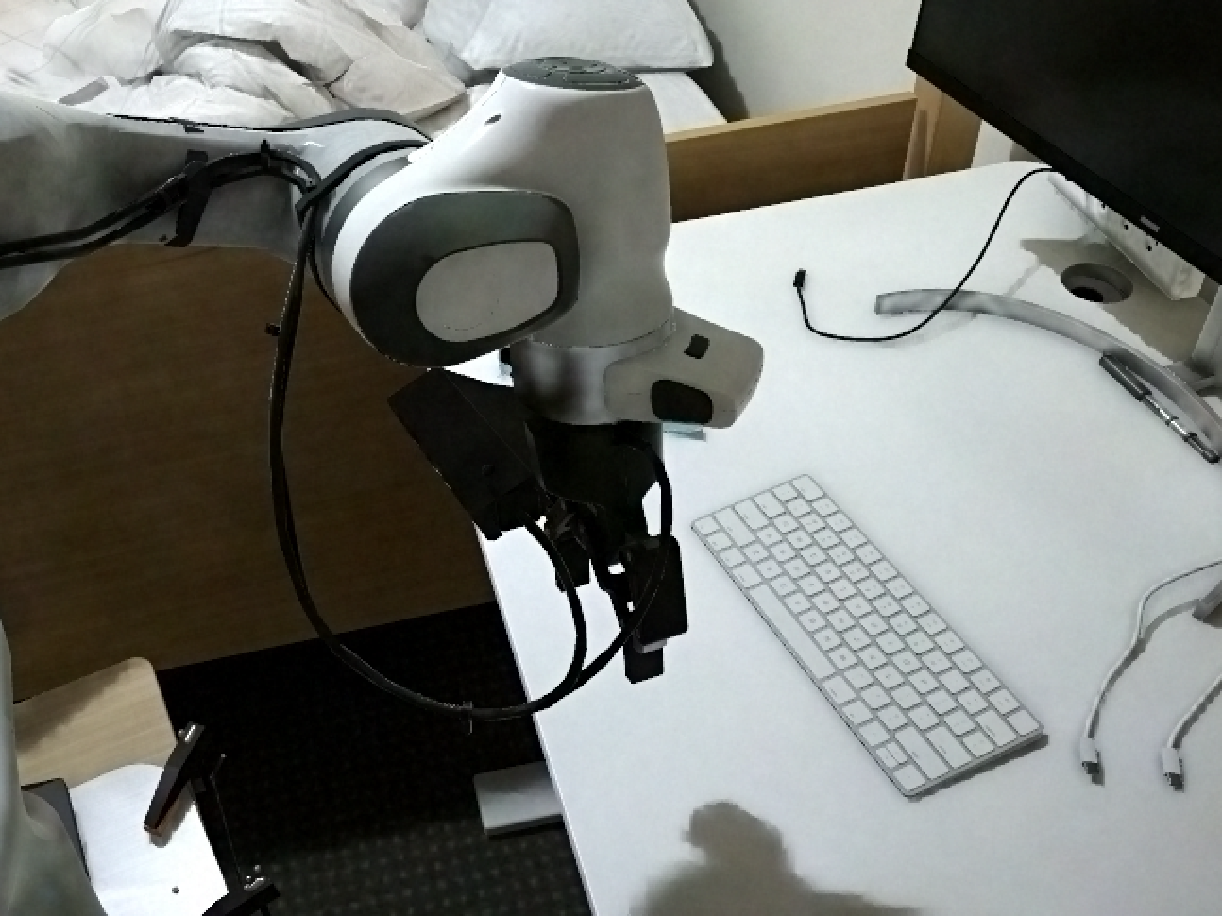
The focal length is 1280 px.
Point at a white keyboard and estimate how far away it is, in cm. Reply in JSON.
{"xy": [805, 569], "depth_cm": 101.1}
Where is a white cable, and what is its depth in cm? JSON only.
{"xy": [1086, 752], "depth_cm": 87.0}
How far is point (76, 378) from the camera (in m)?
1.462
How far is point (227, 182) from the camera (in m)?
0.650
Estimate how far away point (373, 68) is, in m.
2.019
